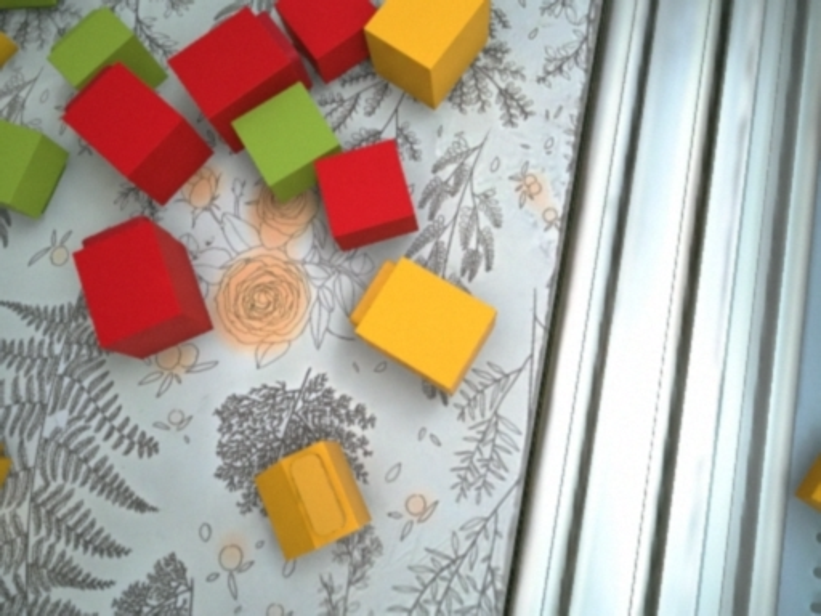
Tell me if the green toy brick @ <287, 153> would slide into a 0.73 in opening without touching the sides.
no
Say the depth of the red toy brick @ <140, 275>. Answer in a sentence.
From where the picture was taken, the red toy brick @ <140, 275> is about 9.8 in away.
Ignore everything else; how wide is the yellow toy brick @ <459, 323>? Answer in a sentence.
The yellow toy brick @ <459, 323> measures 1.8 in across.
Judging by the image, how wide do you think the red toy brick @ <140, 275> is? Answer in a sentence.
Width-wise, the red toy brick @ <140, 275> comes in at 1.7 in.
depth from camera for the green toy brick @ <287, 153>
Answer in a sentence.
The distance between the lens and the green toy brick @ <287, 153> is 10.3 in.
